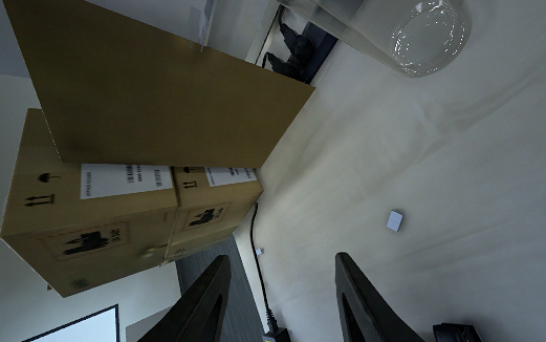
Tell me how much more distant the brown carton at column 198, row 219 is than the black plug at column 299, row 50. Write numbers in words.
one hundred forty-nine millimetres
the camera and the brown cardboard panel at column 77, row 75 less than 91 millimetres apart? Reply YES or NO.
NO
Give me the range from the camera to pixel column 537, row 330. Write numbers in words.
one hundred forty-three millimetres
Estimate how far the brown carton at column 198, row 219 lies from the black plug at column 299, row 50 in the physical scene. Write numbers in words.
three hundred fifty-nine millimetres
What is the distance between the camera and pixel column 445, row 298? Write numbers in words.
one hundred ninety millimetres
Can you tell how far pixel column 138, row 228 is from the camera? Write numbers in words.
three hundred forty-nine millimetres
